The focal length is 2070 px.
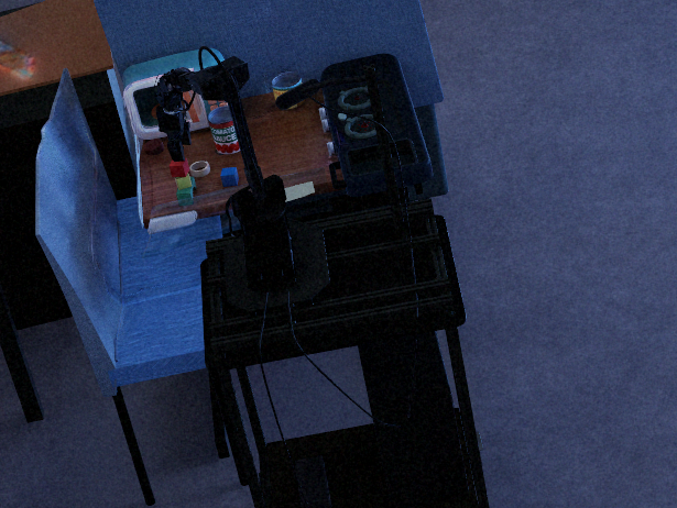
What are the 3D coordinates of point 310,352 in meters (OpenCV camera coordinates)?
(-0.052, 0.185, 3.870)

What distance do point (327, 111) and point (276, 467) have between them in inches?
30.06

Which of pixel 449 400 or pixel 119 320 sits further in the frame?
pixel 119 320

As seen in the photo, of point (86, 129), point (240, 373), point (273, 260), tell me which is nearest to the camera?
point (273, 260)

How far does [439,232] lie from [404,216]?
0.077 metres

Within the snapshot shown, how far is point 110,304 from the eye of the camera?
4.403 metres

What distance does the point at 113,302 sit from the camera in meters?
4.424

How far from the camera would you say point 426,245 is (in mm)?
4023

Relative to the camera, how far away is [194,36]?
4476mm

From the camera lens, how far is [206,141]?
14.624 feet

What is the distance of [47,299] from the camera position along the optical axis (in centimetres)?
516.0

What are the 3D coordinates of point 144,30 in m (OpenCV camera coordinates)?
(-0.418, -0.483, 4.453)

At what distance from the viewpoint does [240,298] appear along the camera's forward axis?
393.6cm

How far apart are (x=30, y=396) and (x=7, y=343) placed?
16.5 cm

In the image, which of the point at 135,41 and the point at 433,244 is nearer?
the point at 433,244

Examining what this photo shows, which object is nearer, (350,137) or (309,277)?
(309,277)

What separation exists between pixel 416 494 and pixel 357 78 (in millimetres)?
889

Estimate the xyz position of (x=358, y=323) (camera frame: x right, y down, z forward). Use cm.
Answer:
(3.7, 13.1, 386.5)

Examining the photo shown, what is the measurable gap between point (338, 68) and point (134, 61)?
44.4 centimetres

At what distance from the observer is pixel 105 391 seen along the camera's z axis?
4335mm

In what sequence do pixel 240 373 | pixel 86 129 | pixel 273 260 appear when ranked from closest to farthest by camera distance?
pixel 273 260, pixel 240 373, pixel 86 129

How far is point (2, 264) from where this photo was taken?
5077 mm

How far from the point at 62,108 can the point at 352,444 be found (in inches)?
38.17
